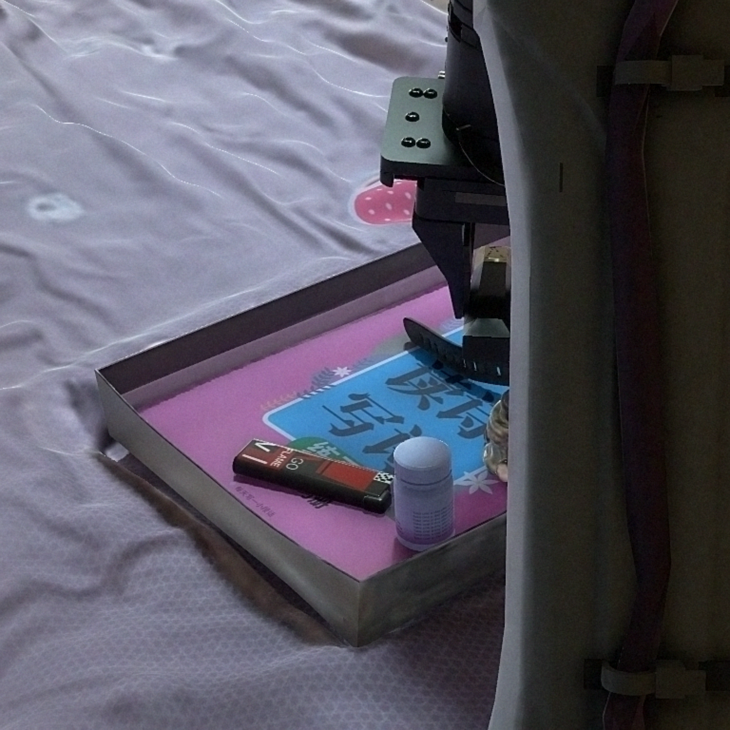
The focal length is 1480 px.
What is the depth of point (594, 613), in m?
0.26
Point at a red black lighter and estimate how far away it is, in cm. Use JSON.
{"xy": [317, 471], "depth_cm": 70.5}
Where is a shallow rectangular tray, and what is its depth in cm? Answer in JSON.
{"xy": [366, 286], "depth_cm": 85.0}
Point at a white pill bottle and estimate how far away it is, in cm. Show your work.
Pixel: (428, 527)
Edge pixels: (394, 511), (454, 509)
Span in the image = sqrt((454 - 394)^2 + (511 - 509)^2) = 60 px
True span ≈ 2.7 cm
Distance = focal length * true span / span in the image = 1480 * 2.7 / 60 = 66.6 cm
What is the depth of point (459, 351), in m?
0.78
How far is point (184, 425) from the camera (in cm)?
76.3
